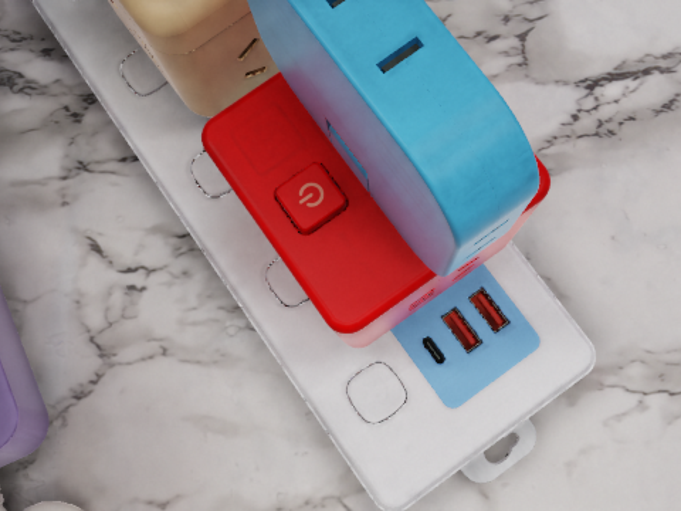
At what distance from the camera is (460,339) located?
21.7 cm

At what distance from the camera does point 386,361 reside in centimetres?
21.2

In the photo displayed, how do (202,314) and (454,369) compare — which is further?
(202,314)

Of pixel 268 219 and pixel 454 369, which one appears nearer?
pixel 268 219

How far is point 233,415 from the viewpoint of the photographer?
24.3 centimetres

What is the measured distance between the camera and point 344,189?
0.529 feet

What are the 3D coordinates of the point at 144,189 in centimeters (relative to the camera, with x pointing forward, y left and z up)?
(26.0, 7.0, 2.4)

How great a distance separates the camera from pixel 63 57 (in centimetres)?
27.2

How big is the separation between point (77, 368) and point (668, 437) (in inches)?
7.77

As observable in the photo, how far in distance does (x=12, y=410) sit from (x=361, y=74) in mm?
167

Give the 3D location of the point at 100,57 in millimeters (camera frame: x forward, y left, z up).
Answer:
(237, 78, 64)

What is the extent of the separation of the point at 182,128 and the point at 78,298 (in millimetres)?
73

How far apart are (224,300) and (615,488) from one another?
0.142 meters

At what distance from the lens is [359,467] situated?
20.7cm

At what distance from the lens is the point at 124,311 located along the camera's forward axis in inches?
9.94

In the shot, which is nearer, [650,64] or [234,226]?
[234,226]

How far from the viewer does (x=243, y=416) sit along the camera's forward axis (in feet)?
0.796
